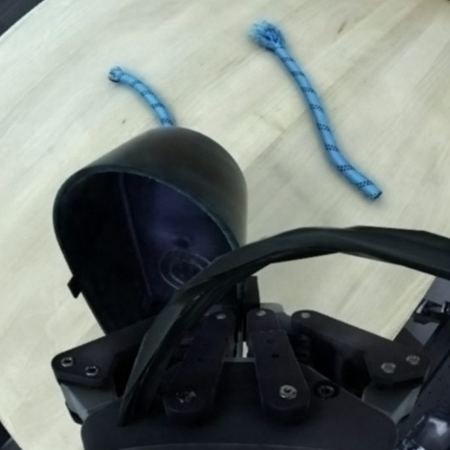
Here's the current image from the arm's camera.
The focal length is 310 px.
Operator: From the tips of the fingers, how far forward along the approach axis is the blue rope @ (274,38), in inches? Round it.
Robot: The blue rope @ (274,38) is 9 in ahead.
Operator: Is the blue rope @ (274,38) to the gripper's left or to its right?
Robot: It's right for the blue rope @ (274,38).
